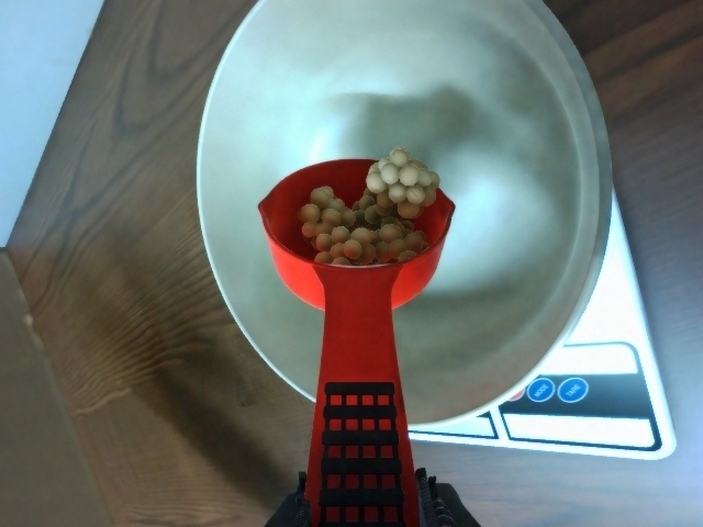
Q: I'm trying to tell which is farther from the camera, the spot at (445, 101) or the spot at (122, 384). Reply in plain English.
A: Measured from the camera, the farther of the spot at (445, 101) and the spot at (122, 384) is the spot at (122, 384).
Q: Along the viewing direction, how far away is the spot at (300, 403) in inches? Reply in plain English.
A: Looking through the camera, the spot at (300, 403) is about 13.2 inches away.
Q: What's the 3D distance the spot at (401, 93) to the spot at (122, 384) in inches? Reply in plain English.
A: Going straight from the spot at (401, 93) to the spot at (122, 384) covers 21.9 inches.
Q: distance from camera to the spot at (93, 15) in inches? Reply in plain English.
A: The spot at (93, 15) has a depth from the camera of 15.6 inches.
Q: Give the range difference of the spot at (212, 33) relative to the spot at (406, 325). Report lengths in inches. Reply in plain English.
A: The distance from the camera to the spot at (212, 33) exceeds that to the spot at (406, 325) by 4.4 inches.
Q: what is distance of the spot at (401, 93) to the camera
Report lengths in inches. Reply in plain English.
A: The distance from the camera to the spot at (401, 93) is 7.2 inches.
